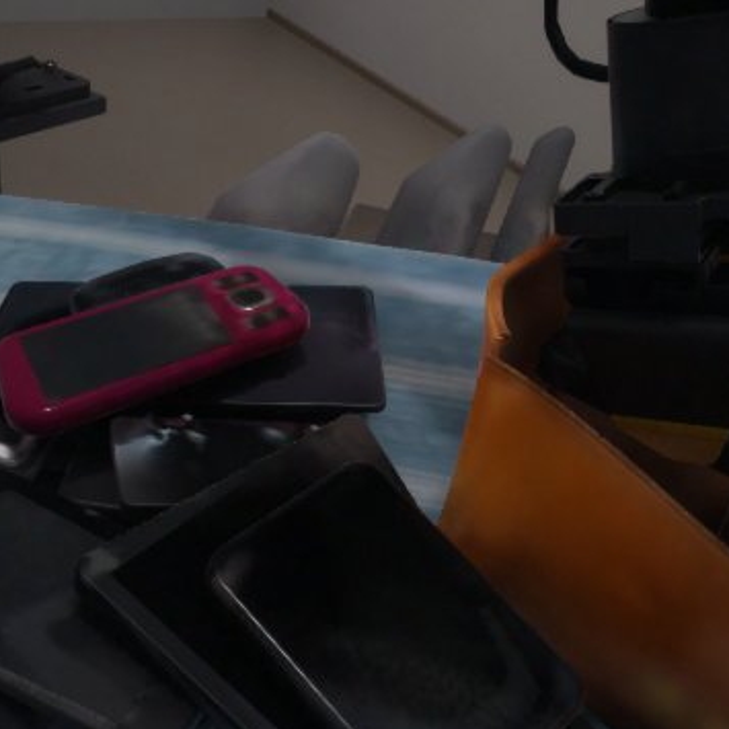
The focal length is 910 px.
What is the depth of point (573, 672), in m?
0.244
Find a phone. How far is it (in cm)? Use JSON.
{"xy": [346, 576], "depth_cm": 24.8}
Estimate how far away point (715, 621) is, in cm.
23.1
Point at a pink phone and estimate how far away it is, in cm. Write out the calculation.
Pixel: (130, 348)
Endpoints: (0, 395), (297, 296)
Size in pixels = sqrt((297 - 0)**2 + (395 - 296)**2) = 313 px
True size ~ 11.2 cm
Depth = focal length * true size / size in pixels = 910 * 11.2 / 313 = 32.6 cm
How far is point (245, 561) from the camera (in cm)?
24.3
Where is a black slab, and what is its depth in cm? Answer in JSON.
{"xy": [109, 580], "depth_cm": 24.0}
